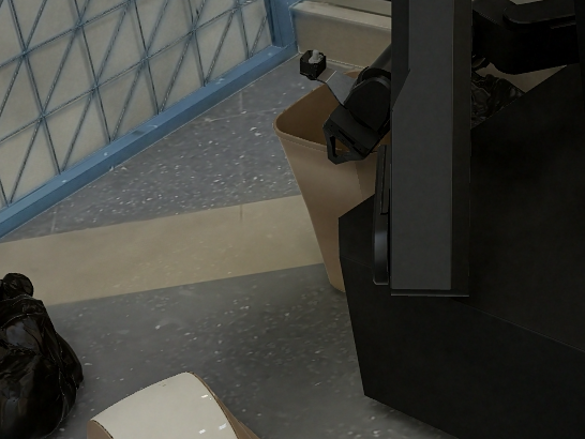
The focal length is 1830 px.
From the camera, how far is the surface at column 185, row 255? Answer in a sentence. I'd estimate 2.71 m.
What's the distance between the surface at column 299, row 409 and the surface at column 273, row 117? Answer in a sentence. I'd say 0.82 m.
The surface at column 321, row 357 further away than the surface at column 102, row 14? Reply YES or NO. NO
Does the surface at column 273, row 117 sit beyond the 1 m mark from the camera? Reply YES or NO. YES
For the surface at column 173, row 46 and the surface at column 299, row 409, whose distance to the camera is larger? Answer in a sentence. That's the surface at column 173, row 46.
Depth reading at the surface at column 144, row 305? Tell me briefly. Estimated at 2.61 m.
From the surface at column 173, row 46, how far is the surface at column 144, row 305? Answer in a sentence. They're about 0.61 m apart.
